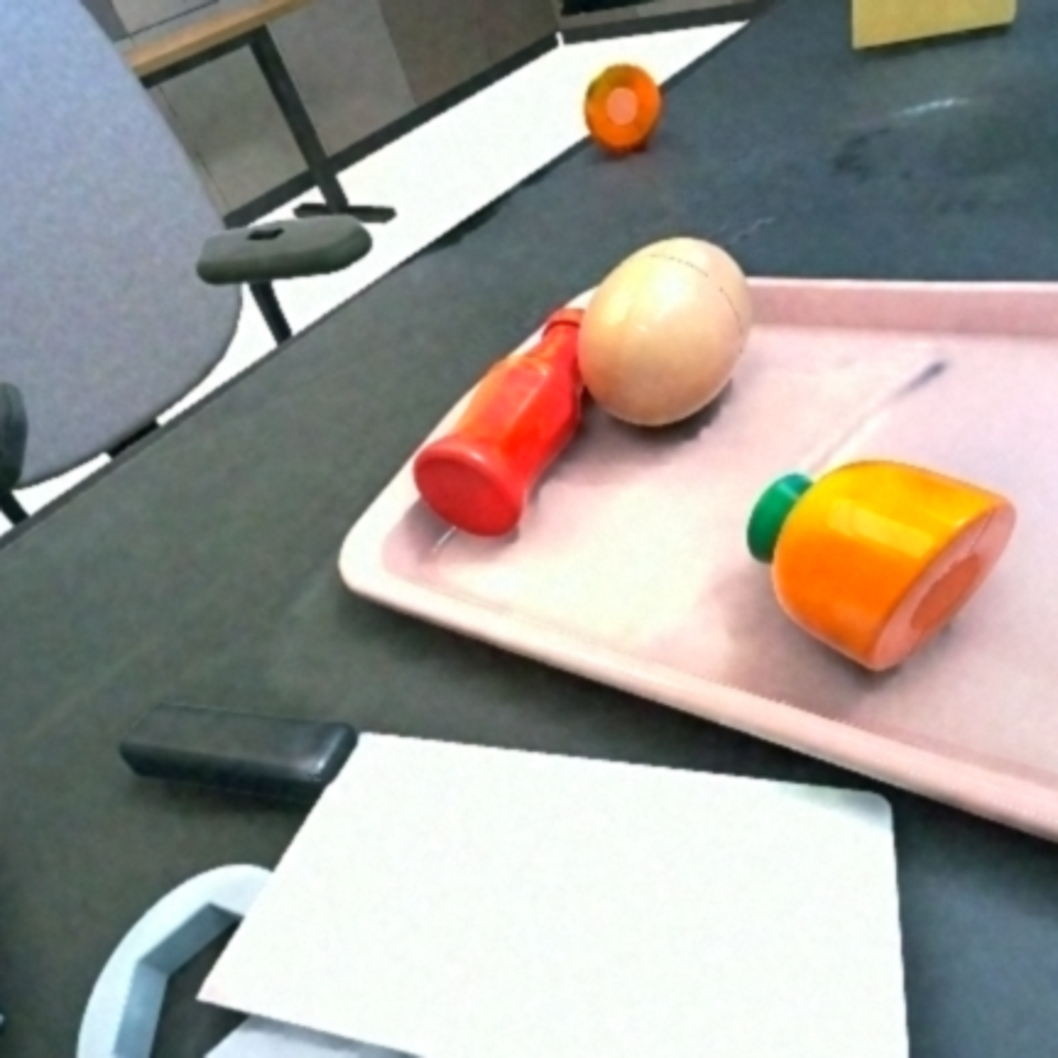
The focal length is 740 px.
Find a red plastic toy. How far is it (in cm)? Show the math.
Position in the image: (478, 503)
Opposite edges: (480, 385), (558, 453)
Apparent size = sqrt((558 - 480)**2 + (453 - 385)**2) = 103 px
Real size ~ 2.7 cm
Depth = focal length * real size / apparent size = 740 * 2.7 / 103 = 19.4 cm
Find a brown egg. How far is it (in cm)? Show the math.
Position in the image: (689, 334)
Opposite edges: (610, 413), (703, 274)
Apparent size = sqrt((703 - 610)**2 + (413 - 274)**2) = 167 px
Real size ~ 4.1 cm
Depth = focal length * real size / apparent size = 740 * 4.1 / 167 = 18.2 cm
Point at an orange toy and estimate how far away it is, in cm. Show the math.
Position in the image: (618, 126)
Opposite edges: (583, 106), (661, 106)
Apparent size = 661 - 583 = 78 px
Real size ~ 3.9 cm
Depth = focal length * real size / apparent size = 740 * 3.9 / 78 = 37.0 cm
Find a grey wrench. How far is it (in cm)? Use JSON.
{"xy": [165, 924], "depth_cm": 13.0}
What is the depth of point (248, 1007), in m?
0.112
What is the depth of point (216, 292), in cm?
86.2
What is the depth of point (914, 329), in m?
0.209
